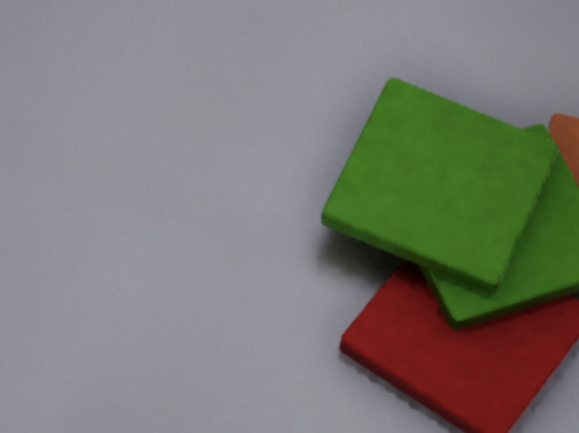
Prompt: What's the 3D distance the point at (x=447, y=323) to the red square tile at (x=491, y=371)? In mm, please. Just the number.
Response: 9

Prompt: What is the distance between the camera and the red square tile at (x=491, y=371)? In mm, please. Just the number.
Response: 367

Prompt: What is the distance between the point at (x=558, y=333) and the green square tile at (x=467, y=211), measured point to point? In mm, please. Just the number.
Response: 21

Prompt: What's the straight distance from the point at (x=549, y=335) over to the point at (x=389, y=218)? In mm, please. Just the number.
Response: 27

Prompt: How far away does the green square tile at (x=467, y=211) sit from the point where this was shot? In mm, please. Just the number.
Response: 372

